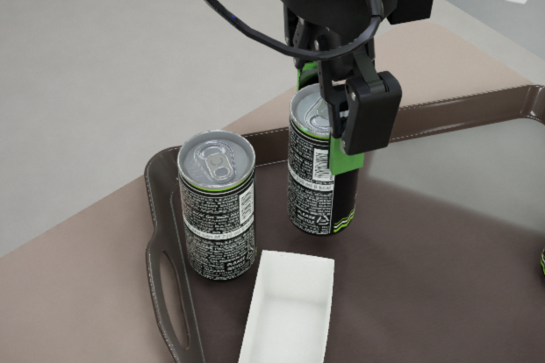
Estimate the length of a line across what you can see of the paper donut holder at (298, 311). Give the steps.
Physical size ≈ 5.4 cm
Edge pixels: (251, 305), (329, 316)
Size in pixels = √((329 - 251)² + (316 - 305)²) = 79 px
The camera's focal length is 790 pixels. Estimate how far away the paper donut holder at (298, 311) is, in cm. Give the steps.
Distance from the camera = focal length × physical size / size in pixels = 790 × 5.4 / 79 = 54.0 cm
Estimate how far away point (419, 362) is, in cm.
56.4
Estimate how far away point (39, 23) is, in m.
2.21
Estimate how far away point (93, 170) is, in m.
1.83
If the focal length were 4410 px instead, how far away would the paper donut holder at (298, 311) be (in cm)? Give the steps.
Distance from the camera = focal length × physical size / size in pixels = 4410 × 5.4 / 79 = 301.4 cm
